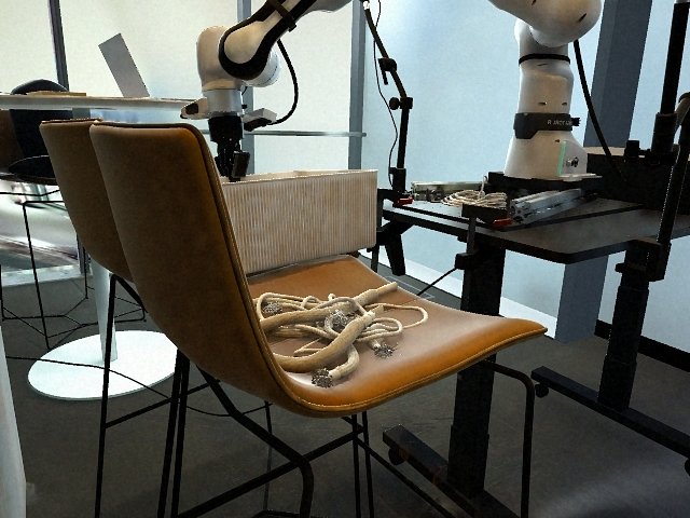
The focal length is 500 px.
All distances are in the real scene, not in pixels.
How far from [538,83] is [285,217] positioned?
2.034ft

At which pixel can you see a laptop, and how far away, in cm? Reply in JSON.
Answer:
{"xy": [113, 46], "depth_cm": 175.8}

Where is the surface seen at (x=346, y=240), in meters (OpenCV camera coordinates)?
(0.003, -0.038, 1.004)

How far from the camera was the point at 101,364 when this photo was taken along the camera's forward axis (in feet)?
6.715

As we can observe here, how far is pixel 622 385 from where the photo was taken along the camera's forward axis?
1.612 m

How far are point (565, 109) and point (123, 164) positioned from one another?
0.933 meters

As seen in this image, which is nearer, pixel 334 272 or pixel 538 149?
pixel 334 272

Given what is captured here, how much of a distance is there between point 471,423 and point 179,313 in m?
0.903

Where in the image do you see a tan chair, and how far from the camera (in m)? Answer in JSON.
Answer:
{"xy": [206, 274], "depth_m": 0.433}

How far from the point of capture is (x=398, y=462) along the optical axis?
1486 mm

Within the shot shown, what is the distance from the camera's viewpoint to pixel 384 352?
61.5 cm

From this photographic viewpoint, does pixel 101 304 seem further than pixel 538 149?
Yes

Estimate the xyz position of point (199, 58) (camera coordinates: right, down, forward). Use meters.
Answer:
(-0.307, -0.424, 1.069)

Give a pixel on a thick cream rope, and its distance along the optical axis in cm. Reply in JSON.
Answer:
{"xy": [304, 364], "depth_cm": 58.8}

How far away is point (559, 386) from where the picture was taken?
1.795 metres

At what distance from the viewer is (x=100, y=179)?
0.773 metres

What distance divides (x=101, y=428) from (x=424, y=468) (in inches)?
32.21

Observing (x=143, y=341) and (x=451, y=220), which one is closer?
(x=451, y=220)

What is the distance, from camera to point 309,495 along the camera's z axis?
1.699ft

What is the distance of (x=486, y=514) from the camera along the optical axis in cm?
119.6
